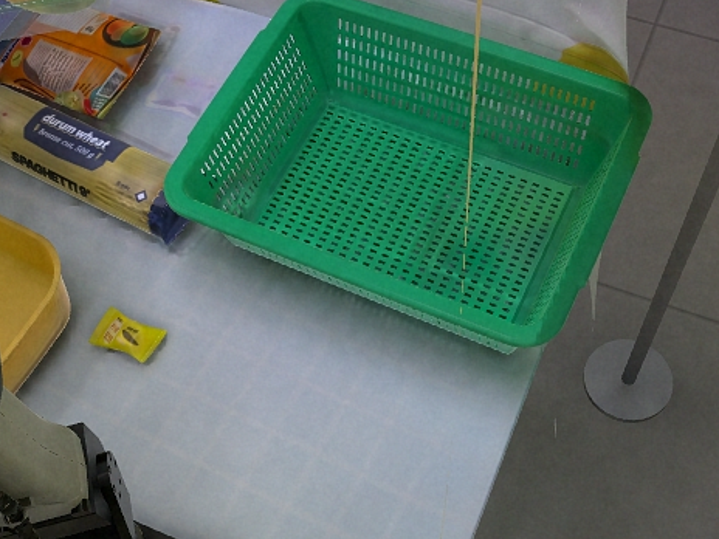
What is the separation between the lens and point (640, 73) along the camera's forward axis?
1956 mm

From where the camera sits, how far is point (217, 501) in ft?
2.700

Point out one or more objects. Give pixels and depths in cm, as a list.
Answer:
- small yellow candy [121,330]: 88.6 cm
- green basket [546,285]: 85.5 cm
- spaghetti pack [17,120]: 97.5 cm

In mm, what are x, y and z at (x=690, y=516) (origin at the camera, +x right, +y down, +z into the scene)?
(495, 370, 1531)

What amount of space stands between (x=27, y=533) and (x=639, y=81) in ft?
5.297

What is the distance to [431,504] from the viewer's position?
2.662ft

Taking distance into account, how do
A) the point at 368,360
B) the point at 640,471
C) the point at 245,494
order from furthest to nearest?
1. the point at 640,471
2. the point at 368,360
3. the point at 245,494

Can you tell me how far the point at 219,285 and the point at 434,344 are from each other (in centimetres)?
20.1

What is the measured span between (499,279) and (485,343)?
0.067 m

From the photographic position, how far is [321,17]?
3.129 feet

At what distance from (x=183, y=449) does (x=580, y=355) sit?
0.968m

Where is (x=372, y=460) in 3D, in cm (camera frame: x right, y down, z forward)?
(1.1, 15.5, 83.2)

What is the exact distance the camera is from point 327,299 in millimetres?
908

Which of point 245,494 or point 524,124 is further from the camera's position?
point 524,124

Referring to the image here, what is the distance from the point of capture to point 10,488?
22.82 inches

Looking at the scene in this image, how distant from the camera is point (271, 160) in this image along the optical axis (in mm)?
962

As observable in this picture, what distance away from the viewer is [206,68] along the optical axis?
105.0cm
